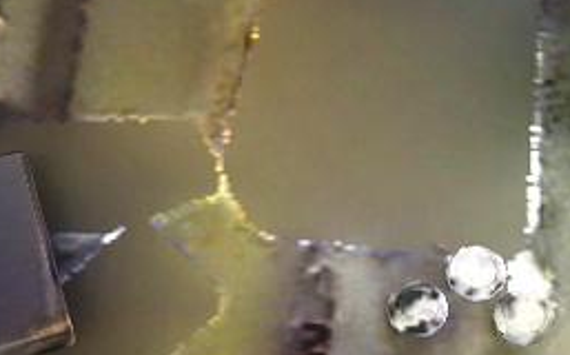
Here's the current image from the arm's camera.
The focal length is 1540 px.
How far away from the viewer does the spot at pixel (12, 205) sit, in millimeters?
That's 273 mm.

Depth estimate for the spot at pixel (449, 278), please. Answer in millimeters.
266 mm or so.

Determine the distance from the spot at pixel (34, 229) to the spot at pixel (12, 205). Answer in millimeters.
Approximately 7 mm.

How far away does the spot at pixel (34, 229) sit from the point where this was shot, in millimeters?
It's about 270 mm away.

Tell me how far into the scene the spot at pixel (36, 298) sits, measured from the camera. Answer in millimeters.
I'd estimate 263 mm.

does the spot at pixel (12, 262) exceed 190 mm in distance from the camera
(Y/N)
Y

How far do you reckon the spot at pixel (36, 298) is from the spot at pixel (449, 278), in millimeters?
Roughly 71 mm.

